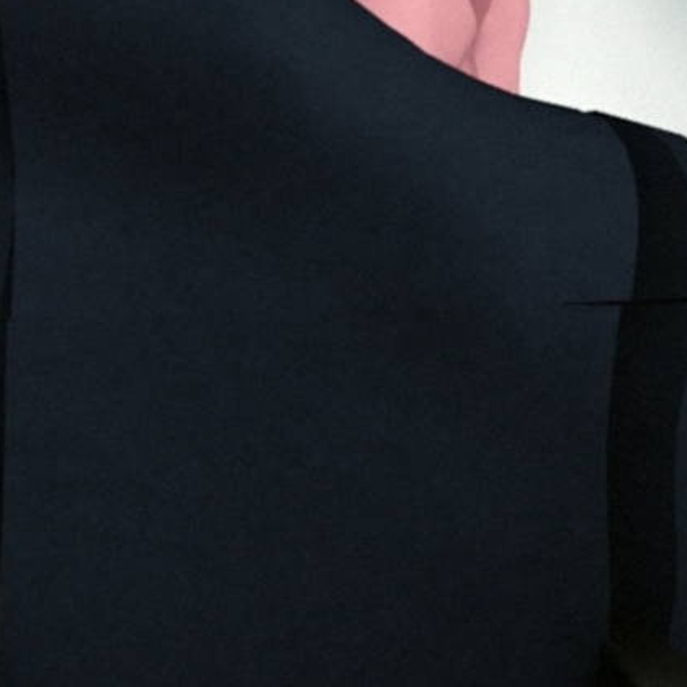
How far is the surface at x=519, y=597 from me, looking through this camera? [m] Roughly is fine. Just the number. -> 0.09
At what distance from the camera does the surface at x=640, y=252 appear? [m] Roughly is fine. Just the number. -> 0.09
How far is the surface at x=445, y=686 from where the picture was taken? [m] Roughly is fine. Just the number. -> 0.09
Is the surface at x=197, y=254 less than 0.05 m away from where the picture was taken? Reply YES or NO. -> NO
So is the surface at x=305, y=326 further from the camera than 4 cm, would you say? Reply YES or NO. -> YES
